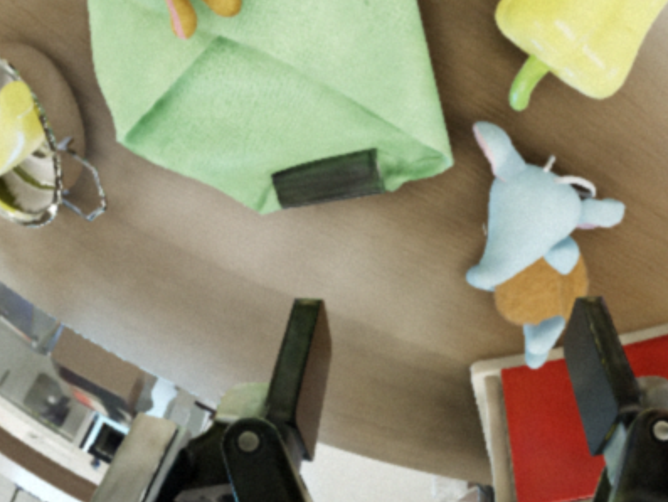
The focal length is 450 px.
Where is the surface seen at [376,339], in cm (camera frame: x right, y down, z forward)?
(2.4, 5.2, 26.0)

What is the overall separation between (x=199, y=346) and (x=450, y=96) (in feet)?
0.762

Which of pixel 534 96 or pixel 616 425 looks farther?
pixel 534 96

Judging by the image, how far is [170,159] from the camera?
0.649 ft

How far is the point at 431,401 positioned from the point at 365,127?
20.4cm

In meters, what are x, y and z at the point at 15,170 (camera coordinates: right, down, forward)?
(-0.200, -0.040, 0.231)

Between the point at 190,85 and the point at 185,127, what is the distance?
0.77 inches

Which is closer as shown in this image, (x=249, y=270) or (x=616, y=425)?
(x=616, y=425)

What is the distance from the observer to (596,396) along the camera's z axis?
0.088 metres

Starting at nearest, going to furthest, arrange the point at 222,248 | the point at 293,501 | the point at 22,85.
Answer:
1. the point at 293,501
2. the point at 22,85
3. the point at 222,248

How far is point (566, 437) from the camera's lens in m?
0.197

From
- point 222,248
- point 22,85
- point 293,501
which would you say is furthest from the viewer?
point 222,248

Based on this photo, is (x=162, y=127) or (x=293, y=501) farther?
(x=162, y=127)

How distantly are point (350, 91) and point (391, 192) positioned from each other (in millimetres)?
53

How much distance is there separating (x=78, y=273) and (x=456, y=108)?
10.46 inches

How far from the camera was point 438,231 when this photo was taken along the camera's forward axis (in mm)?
204

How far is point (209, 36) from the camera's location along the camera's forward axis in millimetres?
157

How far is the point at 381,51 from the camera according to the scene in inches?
5.65

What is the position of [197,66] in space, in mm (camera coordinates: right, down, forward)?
(-58, -72, 168)

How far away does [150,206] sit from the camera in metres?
0.228

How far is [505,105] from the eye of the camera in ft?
0.522

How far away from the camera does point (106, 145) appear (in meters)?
0.209

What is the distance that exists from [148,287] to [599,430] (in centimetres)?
25.7
